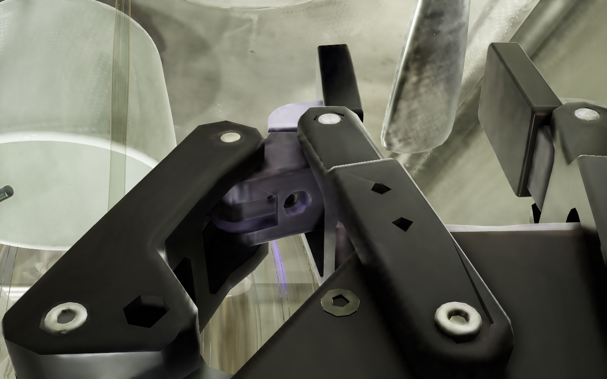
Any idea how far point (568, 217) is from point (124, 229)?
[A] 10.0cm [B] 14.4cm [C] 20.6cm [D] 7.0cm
[D] 7.0cm
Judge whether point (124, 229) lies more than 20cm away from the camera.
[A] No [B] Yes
[A] No
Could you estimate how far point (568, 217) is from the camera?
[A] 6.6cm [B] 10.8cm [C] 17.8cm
[B] 10.8cm
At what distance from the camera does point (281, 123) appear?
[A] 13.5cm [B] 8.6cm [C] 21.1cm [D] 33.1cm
[A] 13.5cm
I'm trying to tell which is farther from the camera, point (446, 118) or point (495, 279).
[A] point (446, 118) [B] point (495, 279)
[A] point (446, 118)
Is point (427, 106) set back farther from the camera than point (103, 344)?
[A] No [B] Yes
[B] Yes
